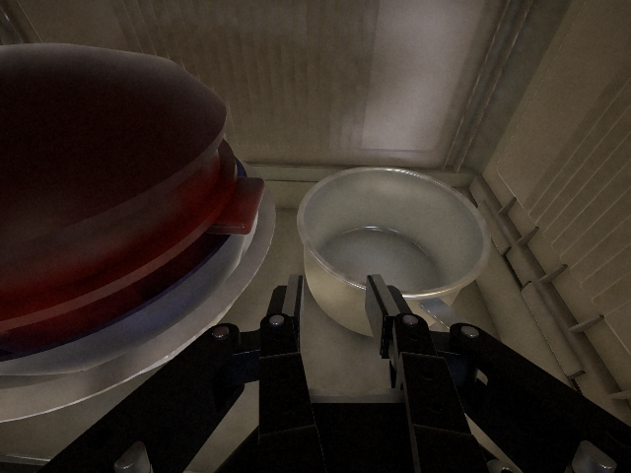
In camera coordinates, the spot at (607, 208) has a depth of 0.155 m.
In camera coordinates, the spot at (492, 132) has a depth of 0.266 m.
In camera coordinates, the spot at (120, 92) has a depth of 0.117 m.
